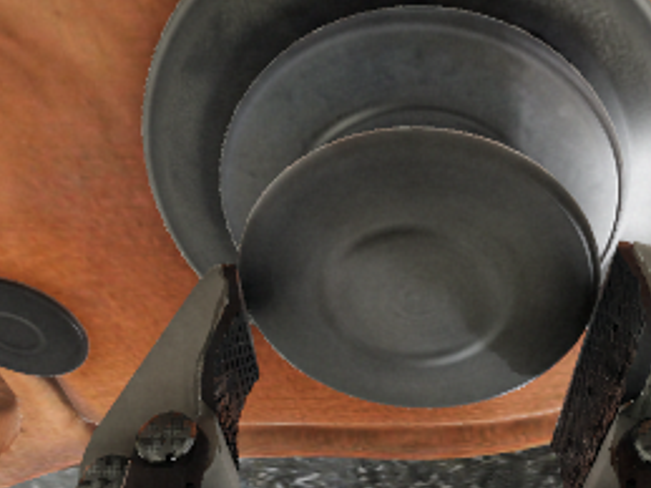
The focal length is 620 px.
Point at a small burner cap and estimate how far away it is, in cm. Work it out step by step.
Location: (383, 270)
Opposite edges: (238, 266), (600, 266)
Apparent size = 600 − 238 = 362 px
True size ≈ 7.2 cm
Depth = focal length × true size / apparent size = 620 × 7.2 / 362 = 12.3 cm
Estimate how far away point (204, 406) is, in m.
0.099
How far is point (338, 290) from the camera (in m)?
0.130
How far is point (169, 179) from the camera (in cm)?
15.7
